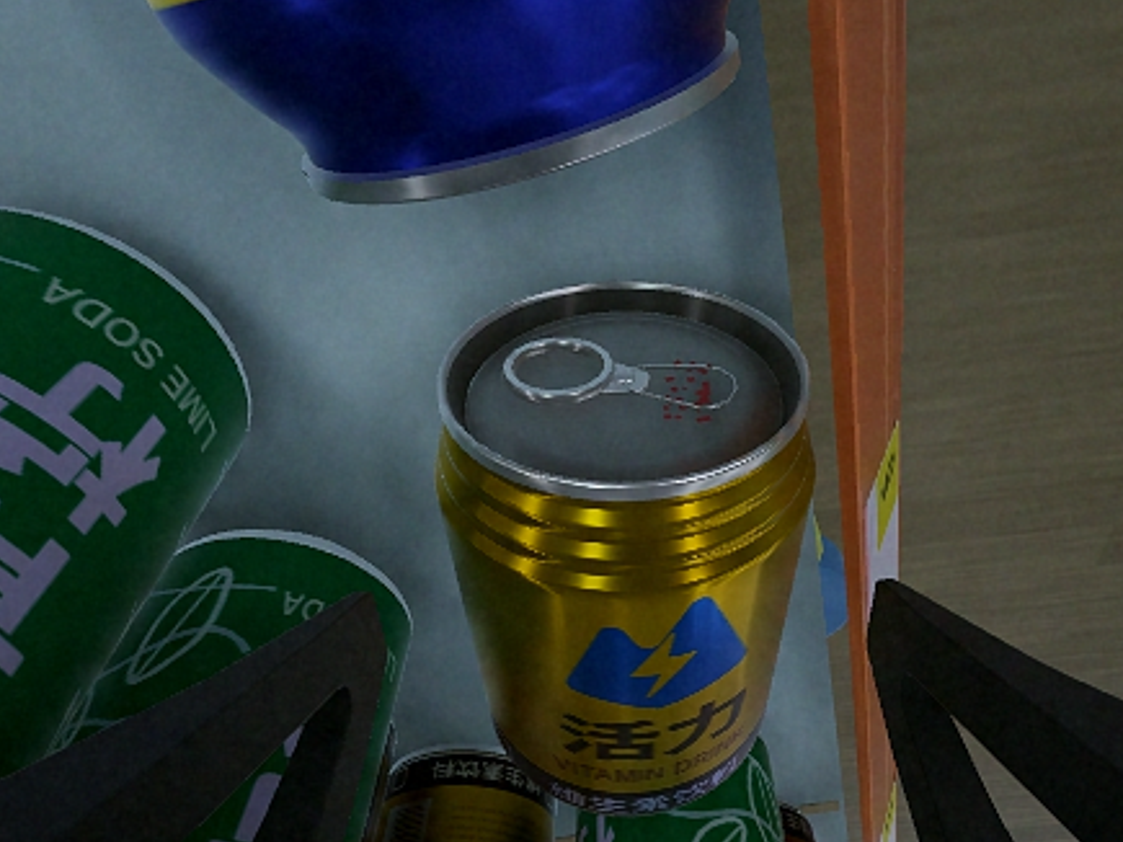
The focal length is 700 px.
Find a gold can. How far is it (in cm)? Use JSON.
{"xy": [613, 677], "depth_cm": 11.1}
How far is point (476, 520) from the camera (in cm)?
10.3
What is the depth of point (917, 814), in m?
0.10
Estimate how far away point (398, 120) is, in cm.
6.4
